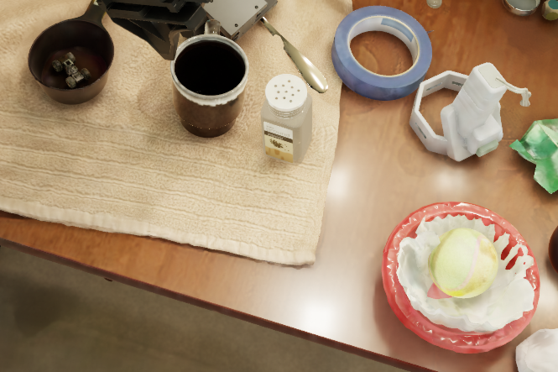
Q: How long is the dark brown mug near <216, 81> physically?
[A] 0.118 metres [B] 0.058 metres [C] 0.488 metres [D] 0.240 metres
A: A
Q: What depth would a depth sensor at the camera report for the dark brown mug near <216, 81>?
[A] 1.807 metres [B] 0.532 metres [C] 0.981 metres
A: C
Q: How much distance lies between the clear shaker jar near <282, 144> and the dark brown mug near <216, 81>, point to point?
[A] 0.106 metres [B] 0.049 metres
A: A
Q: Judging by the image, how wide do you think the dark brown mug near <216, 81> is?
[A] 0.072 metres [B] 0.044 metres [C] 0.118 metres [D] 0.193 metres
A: A
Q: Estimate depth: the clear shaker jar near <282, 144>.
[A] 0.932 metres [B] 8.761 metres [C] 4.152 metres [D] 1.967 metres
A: A
